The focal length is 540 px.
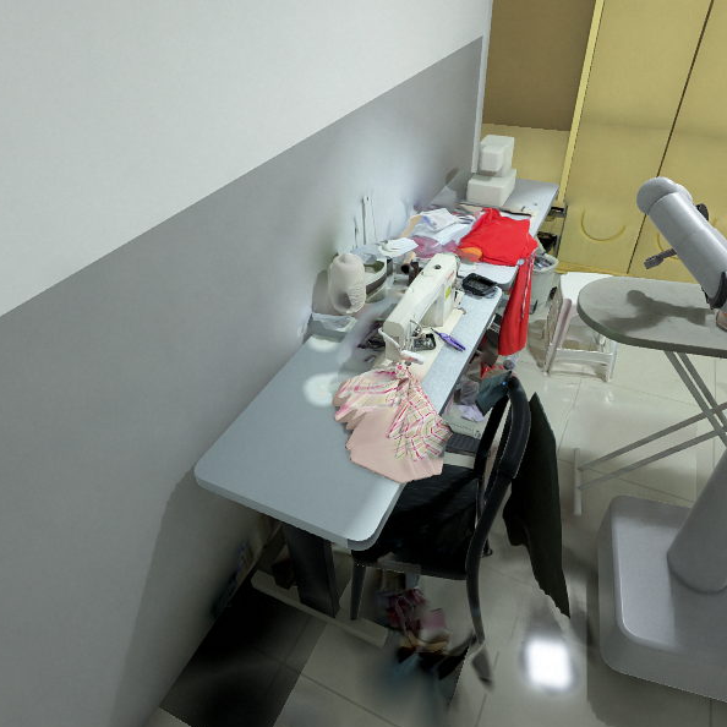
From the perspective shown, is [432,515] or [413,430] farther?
[432,515]

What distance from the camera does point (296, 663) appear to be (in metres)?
1.70

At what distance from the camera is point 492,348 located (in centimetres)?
281.8

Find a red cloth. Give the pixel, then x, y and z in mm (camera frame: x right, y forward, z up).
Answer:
(490, 240), at (506, 2134, 490)

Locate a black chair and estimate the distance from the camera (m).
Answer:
(449, 514), 1.596 m

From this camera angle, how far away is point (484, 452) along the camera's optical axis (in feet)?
5.31

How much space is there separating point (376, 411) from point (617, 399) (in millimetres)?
1606

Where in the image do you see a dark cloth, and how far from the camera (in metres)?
(531,492), 1.366 metres

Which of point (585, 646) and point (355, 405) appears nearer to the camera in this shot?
point (355, 405)

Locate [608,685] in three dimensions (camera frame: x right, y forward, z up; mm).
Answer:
(741, 1610, -973)

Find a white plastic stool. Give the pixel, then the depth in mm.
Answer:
[566,288], 2531 mm

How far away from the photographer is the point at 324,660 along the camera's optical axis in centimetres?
170.8

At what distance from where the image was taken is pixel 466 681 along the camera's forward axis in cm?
164.1

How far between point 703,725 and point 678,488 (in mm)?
869

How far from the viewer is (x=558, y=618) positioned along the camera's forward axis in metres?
1.77

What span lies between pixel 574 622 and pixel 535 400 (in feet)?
3.04

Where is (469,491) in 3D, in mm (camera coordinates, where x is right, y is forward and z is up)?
(328, 1657, -395)

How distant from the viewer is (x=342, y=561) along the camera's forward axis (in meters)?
1.97

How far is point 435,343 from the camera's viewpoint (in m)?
1.75

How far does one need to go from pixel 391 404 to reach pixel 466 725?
959 millimetres
